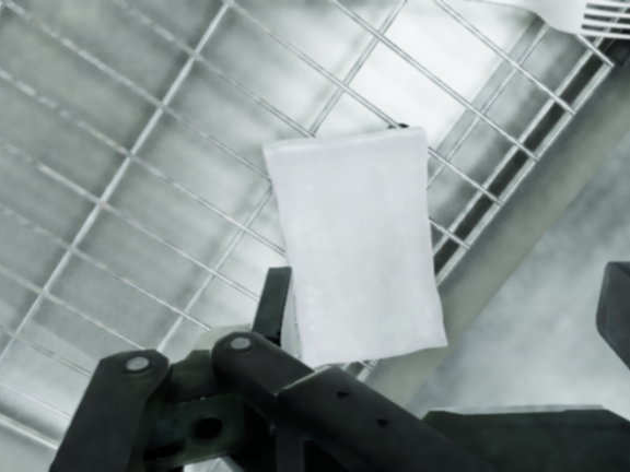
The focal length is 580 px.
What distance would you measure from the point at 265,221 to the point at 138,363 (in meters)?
0.200

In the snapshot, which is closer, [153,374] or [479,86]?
[153,374]

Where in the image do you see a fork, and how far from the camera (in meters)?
(559, 19), 0.253 meters

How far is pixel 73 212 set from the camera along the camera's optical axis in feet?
0.988

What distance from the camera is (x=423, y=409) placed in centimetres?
27.8

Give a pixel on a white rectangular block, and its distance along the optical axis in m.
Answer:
(326, 215), 0.257 m

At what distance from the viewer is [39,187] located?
29.7 centimetres

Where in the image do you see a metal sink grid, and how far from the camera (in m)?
(622, 54), 0.260 m

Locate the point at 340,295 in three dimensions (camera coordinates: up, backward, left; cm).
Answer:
(-2.7, -26.7, -1.2)

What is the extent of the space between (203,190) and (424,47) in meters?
0.131

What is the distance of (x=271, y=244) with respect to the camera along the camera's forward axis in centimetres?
28.1

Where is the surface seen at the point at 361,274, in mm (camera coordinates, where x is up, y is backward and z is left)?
(-18, -264, -21)

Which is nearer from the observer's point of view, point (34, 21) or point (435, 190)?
point (34, 21)

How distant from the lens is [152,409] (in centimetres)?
10.0

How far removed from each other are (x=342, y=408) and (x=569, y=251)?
0.194 metres

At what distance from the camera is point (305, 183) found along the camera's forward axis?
0.252 m

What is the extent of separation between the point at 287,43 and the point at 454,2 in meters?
0.086

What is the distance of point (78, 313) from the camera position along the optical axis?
0.286 m

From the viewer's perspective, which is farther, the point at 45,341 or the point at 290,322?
the point at 45,341

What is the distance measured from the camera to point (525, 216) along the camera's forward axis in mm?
287
